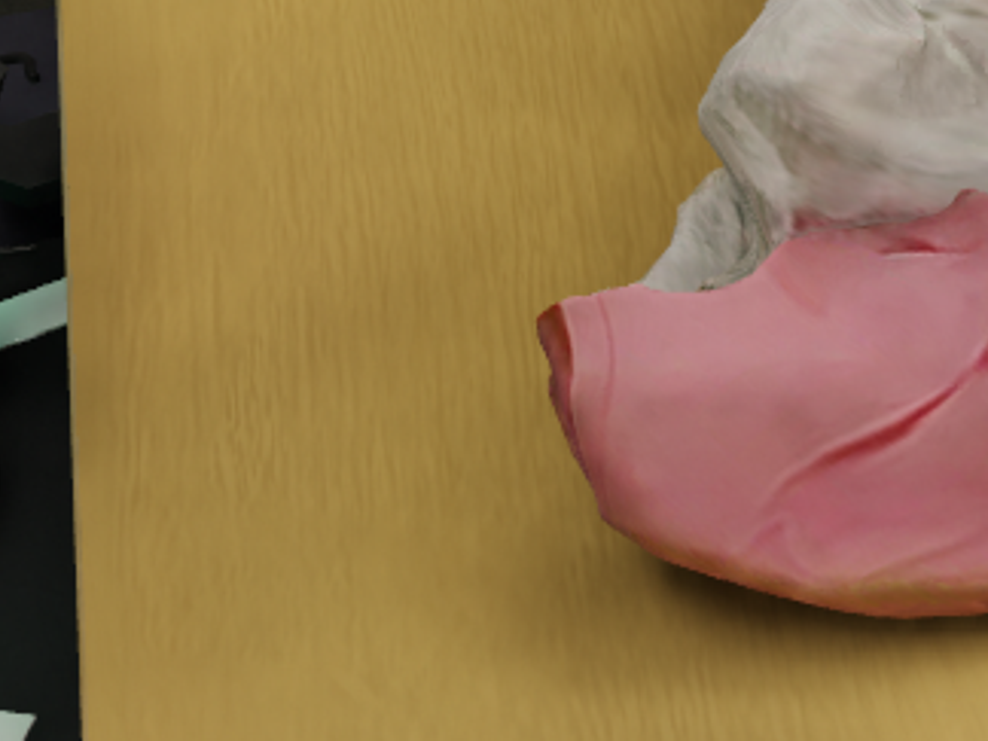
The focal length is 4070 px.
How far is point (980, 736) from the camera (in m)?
1.074
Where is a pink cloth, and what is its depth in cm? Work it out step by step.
Location: (971, 394)
Opposite edges: (920, 615), (925, 216)
Size in the image = √((925 - 920)² + (615 - 216)²) = 399 px
True size ≈ 11.2 cm
Distance = focal length × true size / size in the image = 4070 × 11.2 / 399 = 114.2 cm
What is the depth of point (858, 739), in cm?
108.3
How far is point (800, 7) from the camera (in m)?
1.135
